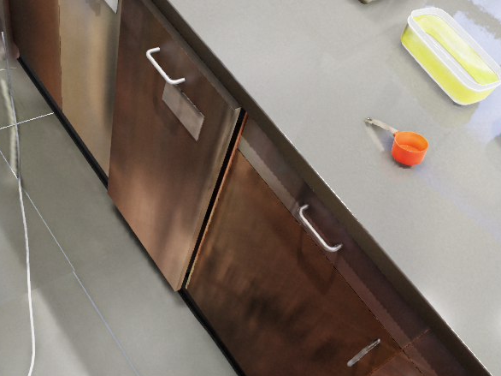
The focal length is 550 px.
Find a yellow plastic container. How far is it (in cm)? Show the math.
Location: (430, 27)
Opposite edges: (409, 16), (488, 95)
Size in pixels = sqrt((488 - 409)**2 + (95 - 16)**2) = 112 px
True size ~ 23.4 cm
Depth = focal length * true size / size in pixels = 550 * 23.4 / 112 = 114.9 cm
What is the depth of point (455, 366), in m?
0.889
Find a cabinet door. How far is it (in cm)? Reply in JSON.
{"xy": [182, 117], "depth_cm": 118.4}
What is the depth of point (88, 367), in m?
1.532
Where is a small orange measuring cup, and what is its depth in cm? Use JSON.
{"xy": [409, 152], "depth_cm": 97.3}
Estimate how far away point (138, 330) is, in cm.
163.1
